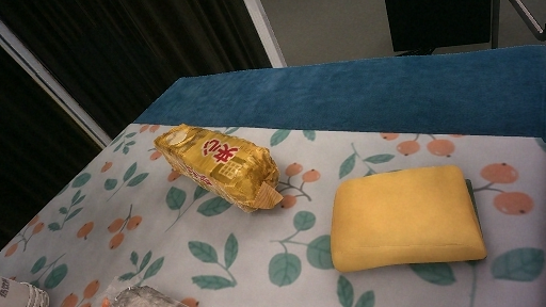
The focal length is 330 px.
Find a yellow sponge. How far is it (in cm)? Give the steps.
Position in the image: (379, 204)
Edges: (331, 224), (477, 210)
Size in pixels = √((477 - 331)² + (224 - 210)²) = 147 px
Physical size ≈ 10.3 cm
Distance from the camera = focal length × physical size / size in pixels = 330 × 10.3 / 147 = 23.1 cm
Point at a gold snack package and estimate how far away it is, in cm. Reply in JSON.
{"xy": [225, 177], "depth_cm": 30.8}
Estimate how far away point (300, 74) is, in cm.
49.0
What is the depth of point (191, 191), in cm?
39.0
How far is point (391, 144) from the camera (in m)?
0.32
